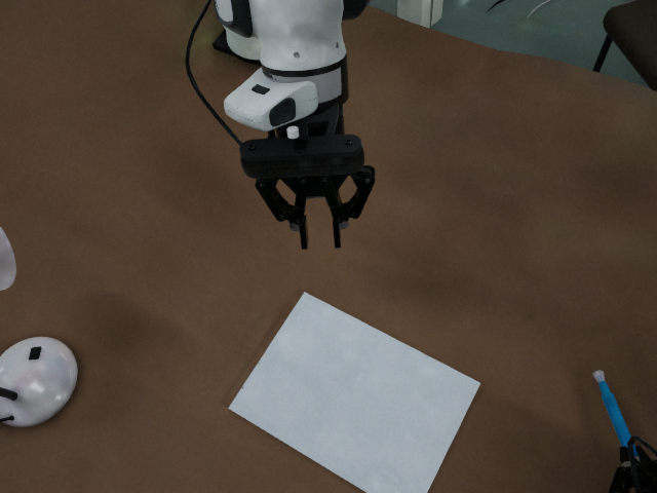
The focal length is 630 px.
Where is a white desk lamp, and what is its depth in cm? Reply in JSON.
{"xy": [39, 366], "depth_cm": 93.6}
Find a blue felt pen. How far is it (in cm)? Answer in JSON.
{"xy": [618, 425], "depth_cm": 80.2}
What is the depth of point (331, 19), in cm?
59.4
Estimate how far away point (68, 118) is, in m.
1.206
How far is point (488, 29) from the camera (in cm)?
224.1
